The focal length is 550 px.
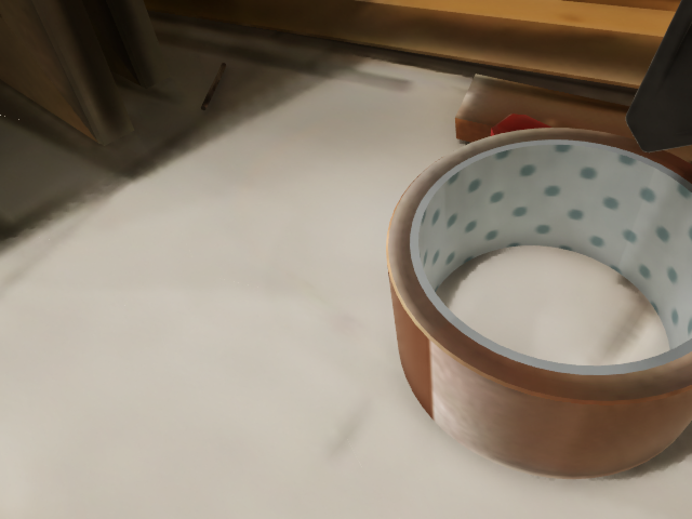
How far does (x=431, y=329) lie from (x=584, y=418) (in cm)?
4.1

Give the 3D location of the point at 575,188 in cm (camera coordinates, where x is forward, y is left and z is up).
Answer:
(19.2, -8.0, 2.5)

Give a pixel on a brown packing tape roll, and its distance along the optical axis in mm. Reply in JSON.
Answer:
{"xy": [531, 182], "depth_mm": 194}

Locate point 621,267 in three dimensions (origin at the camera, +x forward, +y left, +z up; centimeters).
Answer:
(20.3, -10.2, -0.3)

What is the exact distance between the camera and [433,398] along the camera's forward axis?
0.167 metres

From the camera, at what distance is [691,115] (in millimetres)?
134

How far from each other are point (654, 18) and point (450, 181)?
157 millimetres

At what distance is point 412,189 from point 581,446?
0.088 metres

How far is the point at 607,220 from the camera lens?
0.195 m

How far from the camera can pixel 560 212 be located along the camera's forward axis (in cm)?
20.3

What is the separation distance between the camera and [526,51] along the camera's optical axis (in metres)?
0.272

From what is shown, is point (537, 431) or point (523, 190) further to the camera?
point (523, 190)

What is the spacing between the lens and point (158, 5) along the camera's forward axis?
398 mm

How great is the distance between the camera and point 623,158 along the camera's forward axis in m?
0.174

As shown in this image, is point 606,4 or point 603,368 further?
point 606,4

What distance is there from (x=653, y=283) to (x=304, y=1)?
249 millimetres

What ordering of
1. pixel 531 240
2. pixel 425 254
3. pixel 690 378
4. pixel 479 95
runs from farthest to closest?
1. pixel 479 95
2. pixel 531 240
3. pixel 425 254
4. pixel 690 378

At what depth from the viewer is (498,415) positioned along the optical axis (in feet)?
0.469
